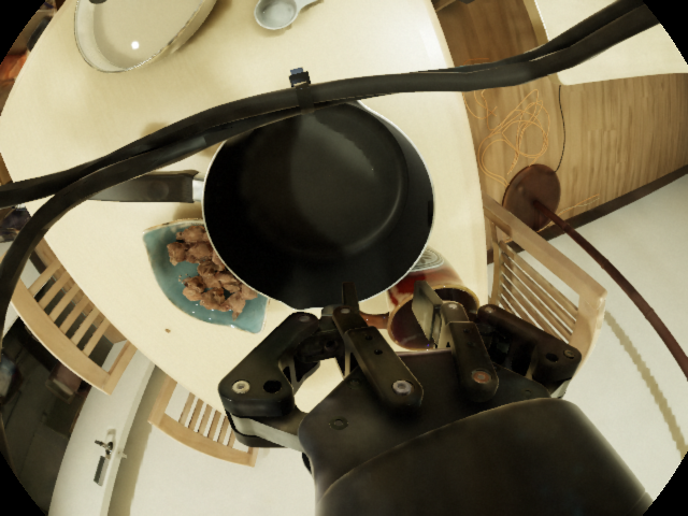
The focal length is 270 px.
[INFO] sensor-to-floor lamp at (536, 200) distance: 1.089 m
[INFO] camera depth of the chair at (75, 361): 0.425 m
[INFO] est. distance the chair at (75, 361) to the floor lamp at (536, 200): 1.871 m
[INFO] the spot at pixel (363, 199) distance from viewpoint: 0.308 m
[INFO] the spot at pixel (559, 355) distance to camera: 0.077 m
[INFO] closest between the spot at pixel (291, 300) and the spot at pixel (366, 307): the spot at pixel (291, 300)
